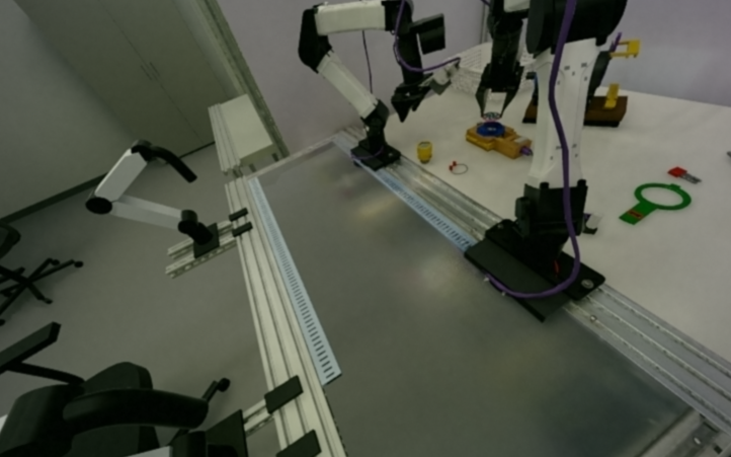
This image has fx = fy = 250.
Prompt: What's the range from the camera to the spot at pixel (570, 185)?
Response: 402 millimetres

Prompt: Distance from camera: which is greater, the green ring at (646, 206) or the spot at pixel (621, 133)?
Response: the spot at pixel (621, 133)

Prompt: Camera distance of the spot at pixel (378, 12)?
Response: 619 millimetres

